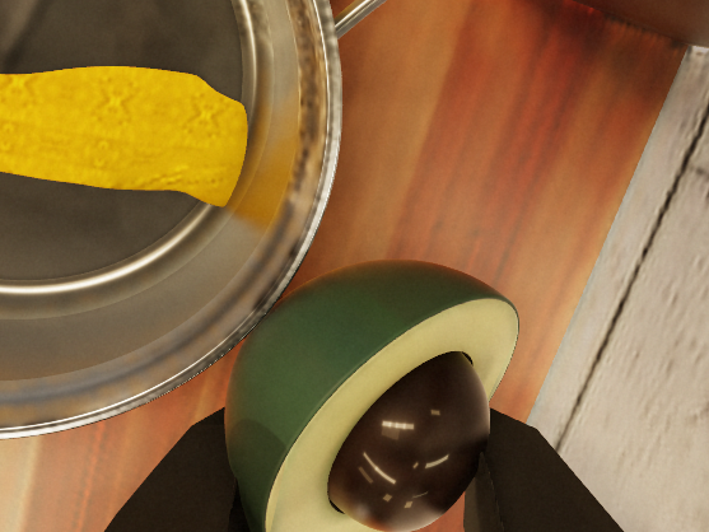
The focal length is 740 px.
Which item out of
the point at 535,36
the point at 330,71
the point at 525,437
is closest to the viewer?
the point at 330,71

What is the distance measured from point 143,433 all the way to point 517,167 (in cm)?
9.6

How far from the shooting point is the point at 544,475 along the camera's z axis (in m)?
0.108

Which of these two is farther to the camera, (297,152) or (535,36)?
(535,36)

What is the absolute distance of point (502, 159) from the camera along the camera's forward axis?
0.150m

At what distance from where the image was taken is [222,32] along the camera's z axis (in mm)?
122

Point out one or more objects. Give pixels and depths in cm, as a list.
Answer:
- yellow cloth (24, 136): 12.1 cm
- avocado (318, 437): 9.7 cm

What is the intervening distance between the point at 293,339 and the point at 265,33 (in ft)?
0.173

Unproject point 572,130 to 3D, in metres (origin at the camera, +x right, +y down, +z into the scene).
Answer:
(0.045, -0.028, 0.151)

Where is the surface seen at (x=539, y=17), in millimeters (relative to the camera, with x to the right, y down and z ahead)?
(35, -48, 141)

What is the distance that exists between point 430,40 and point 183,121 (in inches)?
1.91

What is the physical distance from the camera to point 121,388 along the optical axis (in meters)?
0.112

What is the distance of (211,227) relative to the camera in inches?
5.18

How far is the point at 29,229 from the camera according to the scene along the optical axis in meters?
0.128

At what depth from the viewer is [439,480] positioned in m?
0.104

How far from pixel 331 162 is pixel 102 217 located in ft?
0.164

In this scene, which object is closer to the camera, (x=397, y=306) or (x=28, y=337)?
(x=397, y=306)

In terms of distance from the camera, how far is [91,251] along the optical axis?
0.132 meters
